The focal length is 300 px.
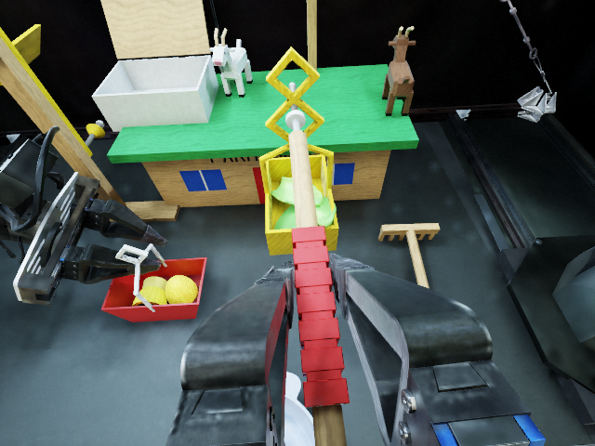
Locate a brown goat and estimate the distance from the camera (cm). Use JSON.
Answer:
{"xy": [396, 72], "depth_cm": 34.0}

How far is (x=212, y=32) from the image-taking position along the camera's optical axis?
475 millimetres

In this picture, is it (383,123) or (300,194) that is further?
(383,123)

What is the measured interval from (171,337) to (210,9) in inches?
18.31

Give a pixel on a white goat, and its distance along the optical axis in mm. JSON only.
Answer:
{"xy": [232, 57], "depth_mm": 385}

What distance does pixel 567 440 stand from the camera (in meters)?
0.289

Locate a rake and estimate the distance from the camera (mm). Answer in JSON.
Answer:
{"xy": [392, 229], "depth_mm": 410}

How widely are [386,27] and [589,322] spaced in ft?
1.587

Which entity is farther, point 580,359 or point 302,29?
point 302,29

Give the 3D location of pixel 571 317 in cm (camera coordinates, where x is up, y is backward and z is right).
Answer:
(-9.8, -31.5, 28.4)

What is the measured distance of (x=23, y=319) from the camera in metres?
0.392

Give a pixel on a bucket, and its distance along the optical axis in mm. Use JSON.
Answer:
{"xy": [112, 303], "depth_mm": 362}

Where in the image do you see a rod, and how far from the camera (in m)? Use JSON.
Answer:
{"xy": [310, 242], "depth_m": 0.142}

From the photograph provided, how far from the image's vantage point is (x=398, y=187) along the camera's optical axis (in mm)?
503

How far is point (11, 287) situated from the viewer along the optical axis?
0.422 m

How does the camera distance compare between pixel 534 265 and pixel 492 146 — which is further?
pixel 492 146

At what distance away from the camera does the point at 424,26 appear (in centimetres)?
49.7

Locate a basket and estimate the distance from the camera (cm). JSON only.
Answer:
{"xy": [276, 173], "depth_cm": 30.8}

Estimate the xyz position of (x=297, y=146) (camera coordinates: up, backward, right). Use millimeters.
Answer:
(45, -179, 0)

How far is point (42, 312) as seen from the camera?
39.6 centimetres

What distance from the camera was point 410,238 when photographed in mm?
403

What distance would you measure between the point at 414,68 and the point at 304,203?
1.705 feet
